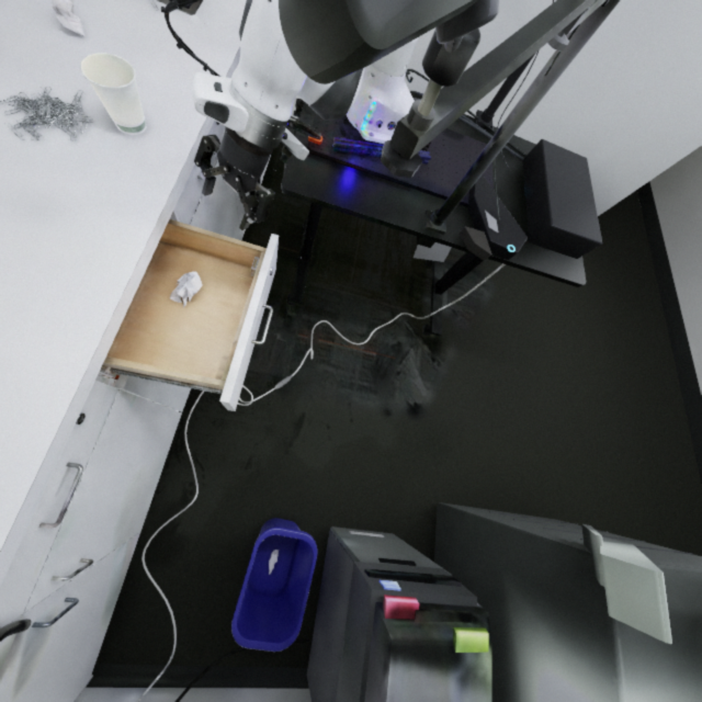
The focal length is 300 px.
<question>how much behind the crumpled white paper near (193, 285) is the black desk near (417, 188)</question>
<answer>It's 18.4 cm deeper.</answer>
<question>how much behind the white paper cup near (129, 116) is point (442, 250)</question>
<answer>It's 92.8 cm deeper.</answer>
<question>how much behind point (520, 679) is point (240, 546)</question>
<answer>It's 35.9 cm deeper.</answer>
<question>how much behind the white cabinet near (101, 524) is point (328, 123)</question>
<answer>It's 13.3 cm deeper.</answer>
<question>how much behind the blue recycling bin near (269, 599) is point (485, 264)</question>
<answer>It's 87.5 cm deeper.</answer>
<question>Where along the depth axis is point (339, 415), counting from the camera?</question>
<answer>Its depth is about 146.0 cm.</answer>
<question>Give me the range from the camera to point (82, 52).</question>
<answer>Roughly 68.8 cm.</answer>
